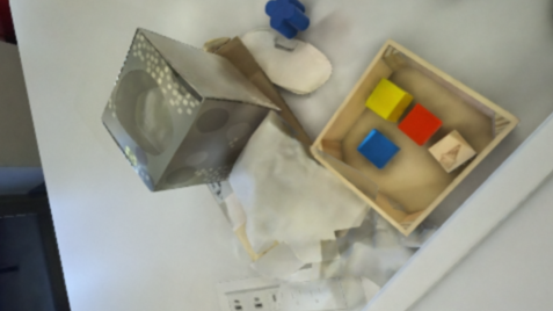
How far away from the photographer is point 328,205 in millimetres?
362

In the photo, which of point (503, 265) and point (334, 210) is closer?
point (503, 265)

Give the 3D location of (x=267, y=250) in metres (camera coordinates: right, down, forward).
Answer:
(-0.013, 0.119, 0.406)

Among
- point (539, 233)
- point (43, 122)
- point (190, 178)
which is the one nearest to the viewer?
point (539, 233)

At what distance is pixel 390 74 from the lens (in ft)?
1.256

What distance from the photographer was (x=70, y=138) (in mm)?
717

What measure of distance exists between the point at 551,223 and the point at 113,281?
696 millimetres

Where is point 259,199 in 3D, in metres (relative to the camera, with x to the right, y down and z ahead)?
(-0.021, 0.052, 0.387)

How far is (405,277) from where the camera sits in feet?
0.849

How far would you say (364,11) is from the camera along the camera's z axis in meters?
0.405

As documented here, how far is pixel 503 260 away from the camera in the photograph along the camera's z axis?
232 millimetres

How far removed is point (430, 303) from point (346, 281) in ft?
0.520

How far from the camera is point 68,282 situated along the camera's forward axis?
2.387 ft

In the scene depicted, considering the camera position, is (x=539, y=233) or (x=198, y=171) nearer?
(x=539, y=233)

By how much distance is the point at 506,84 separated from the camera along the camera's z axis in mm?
335

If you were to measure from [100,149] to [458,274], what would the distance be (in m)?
0.648

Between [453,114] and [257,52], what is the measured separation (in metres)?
0.256
